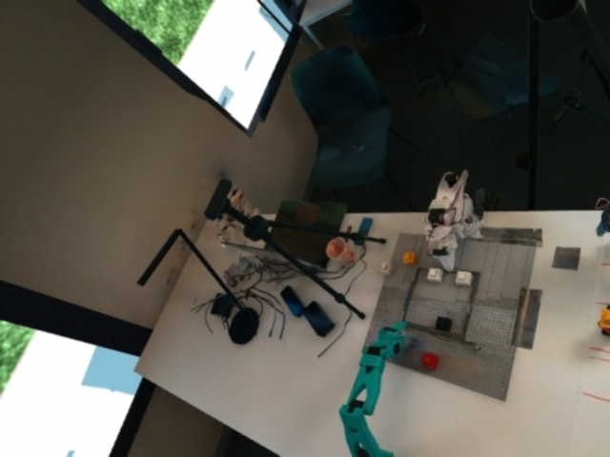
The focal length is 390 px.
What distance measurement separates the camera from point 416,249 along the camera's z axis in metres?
1.168

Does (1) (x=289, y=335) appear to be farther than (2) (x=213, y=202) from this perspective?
Yes

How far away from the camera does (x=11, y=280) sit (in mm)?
1465

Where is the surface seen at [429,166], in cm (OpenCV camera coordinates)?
(71.4, -35.9, 224.4)

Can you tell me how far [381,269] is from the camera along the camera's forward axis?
118.5 cm

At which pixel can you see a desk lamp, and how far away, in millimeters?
(244, 324), 1445 millimeters

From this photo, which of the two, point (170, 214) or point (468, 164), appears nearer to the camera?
point (170, 214)

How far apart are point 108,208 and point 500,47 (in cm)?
188.4

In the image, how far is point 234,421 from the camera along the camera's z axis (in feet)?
4.215

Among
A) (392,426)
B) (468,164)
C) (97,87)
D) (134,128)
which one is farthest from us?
(468,164)

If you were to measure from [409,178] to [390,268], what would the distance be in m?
1.245

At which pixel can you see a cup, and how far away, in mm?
(337, 252), 1318 mm

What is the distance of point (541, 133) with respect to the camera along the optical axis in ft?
6.297

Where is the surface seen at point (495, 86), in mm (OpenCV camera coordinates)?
(812, -608, 1668)

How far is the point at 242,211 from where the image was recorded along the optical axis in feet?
5.579

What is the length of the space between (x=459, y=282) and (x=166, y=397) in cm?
157.9

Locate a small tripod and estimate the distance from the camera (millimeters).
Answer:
[255, 224], 920 millimeters

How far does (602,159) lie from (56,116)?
90.67 inches

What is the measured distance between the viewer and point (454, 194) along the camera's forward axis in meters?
1.005

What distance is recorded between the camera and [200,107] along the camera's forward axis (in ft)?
6.857
